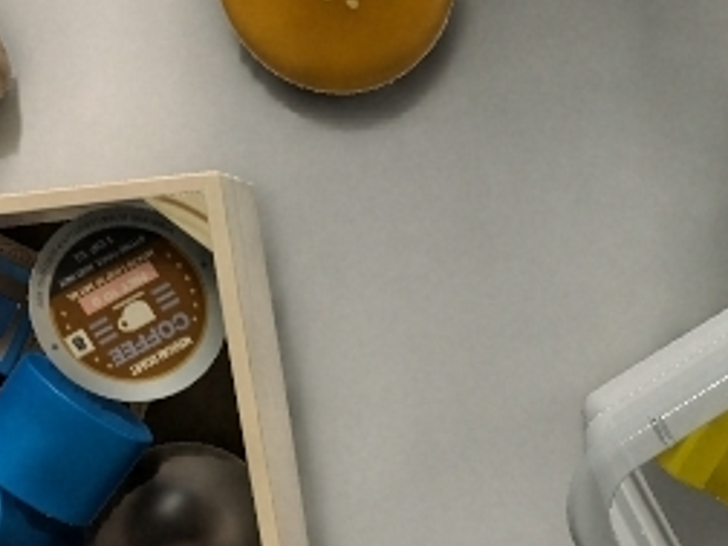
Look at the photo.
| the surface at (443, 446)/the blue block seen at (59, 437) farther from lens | surface at (443, 446) |
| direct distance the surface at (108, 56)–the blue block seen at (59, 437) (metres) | 0.118 |
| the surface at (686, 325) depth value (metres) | 0.271 |
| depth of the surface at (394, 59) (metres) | 0.256 |
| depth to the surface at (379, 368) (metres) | 0.272 |
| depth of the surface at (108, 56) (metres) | 0.268 |
